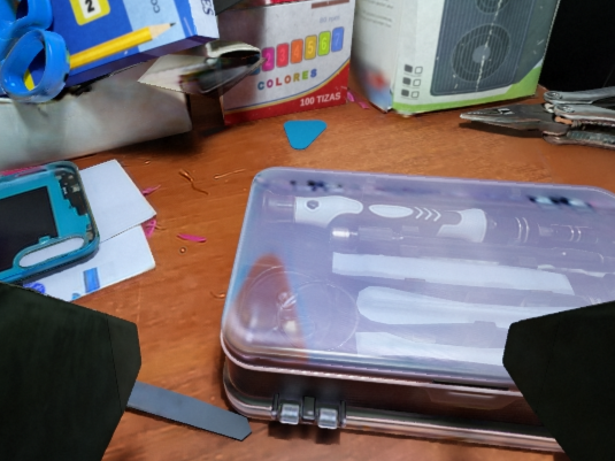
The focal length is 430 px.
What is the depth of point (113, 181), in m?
0.249
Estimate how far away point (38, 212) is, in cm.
22.7
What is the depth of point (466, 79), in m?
0.290
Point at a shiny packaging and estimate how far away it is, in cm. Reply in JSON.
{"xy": [213, 76], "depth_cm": 23.4}
